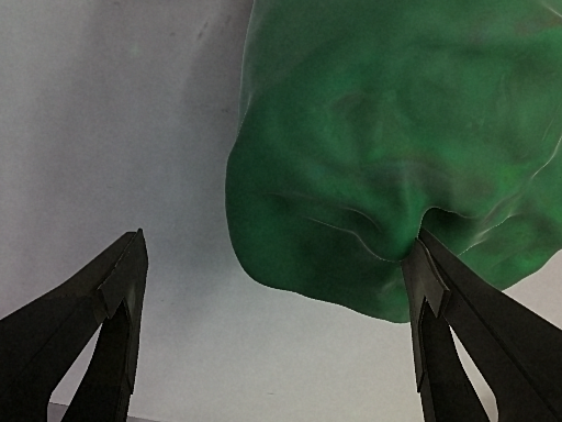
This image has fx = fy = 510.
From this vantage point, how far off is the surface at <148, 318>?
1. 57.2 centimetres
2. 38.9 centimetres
2.
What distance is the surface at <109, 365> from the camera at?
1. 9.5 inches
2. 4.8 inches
2.
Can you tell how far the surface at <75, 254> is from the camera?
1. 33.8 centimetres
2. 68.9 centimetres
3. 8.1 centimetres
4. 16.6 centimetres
1.
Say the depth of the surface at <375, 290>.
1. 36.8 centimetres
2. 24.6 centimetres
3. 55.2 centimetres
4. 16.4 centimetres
4.
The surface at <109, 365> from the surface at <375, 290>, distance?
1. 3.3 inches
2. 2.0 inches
1.
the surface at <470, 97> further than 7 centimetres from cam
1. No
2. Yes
2.
